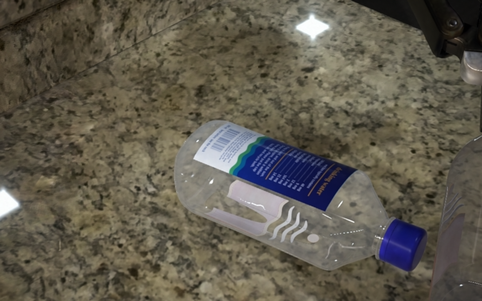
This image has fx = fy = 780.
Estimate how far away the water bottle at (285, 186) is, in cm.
54.1
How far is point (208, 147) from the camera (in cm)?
55.2
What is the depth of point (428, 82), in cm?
71.3
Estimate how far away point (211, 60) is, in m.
0.754
